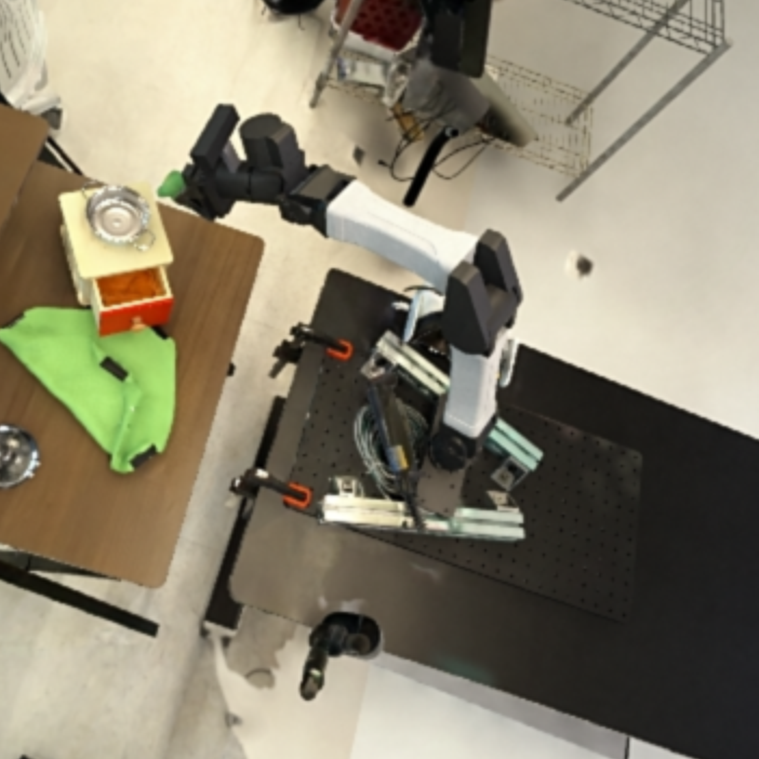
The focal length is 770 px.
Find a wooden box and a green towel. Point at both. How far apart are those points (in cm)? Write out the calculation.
Wooden box: at (96, 251), depth ≈ 119.0 cm
Green towel: at (63, 353), depth ≈ 122.7 cm
Offset in the image plane ≈ 17.0 cm
Depth offset = 122.7 − 119.0 = 3.7 cm
Distance = √(offset in the image plane² + depth offset²) = √(17.0² + 3.7²) = 17.4 cm
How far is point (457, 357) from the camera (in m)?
0.994
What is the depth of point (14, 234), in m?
1.290
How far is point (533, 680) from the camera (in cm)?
118.6
